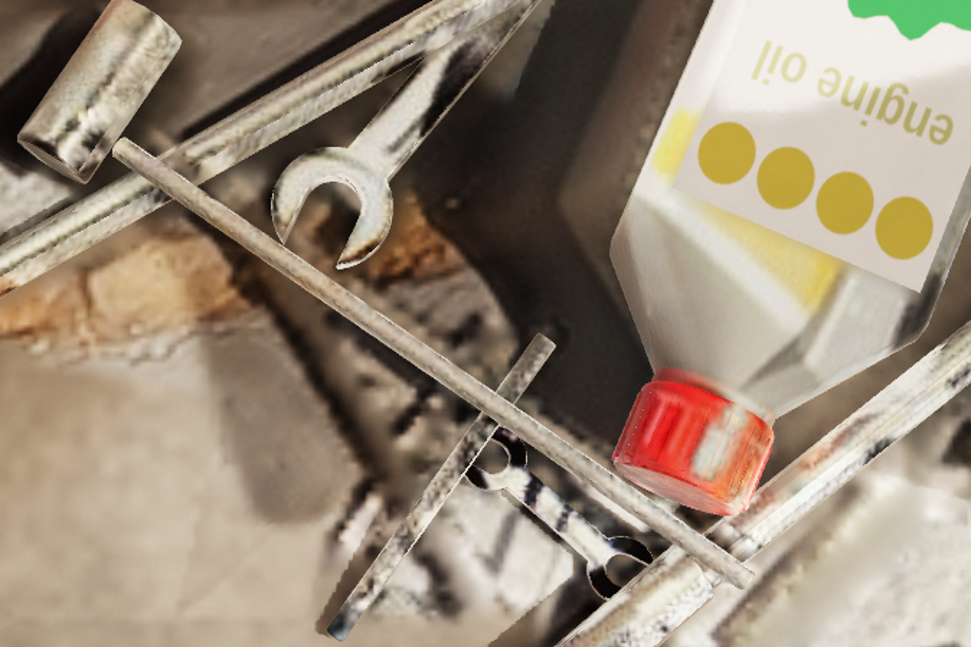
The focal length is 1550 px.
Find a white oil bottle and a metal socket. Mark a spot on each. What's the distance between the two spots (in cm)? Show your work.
White oil bottle: pixel (817, 251), depth ≈ 37.3 cm
Metal socket: pixel (98, 110), depth ≈ 40.9 cm
Offset in the image plane ≈ 18.7 cm
Depth offset = 40.9 − 37.3 = 3.6 cm
Straight-line distance = √(offset in the image plane² + depth offset²) = √(18.7² + 3.6²) = 19.0 cm
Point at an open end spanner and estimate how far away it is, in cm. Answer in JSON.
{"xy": [362, 169], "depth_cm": 42.5}
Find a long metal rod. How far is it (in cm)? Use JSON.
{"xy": [307, 100], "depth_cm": 41.7}
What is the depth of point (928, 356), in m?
0.417
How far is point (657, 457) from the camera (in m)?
0.375
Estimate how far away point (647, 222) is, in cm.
37.7
